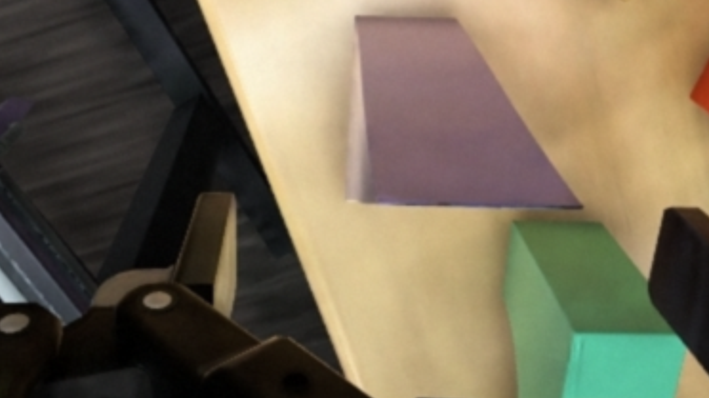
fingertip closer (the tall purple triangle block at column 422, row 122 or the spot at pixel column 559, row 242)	tall purple triangle block at column 422, row 122
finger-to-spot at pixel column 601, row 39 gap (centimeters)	15
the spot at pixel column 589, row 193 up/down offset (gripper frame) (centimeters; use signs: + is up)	-5
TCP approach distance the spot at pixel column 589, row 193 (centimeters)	12
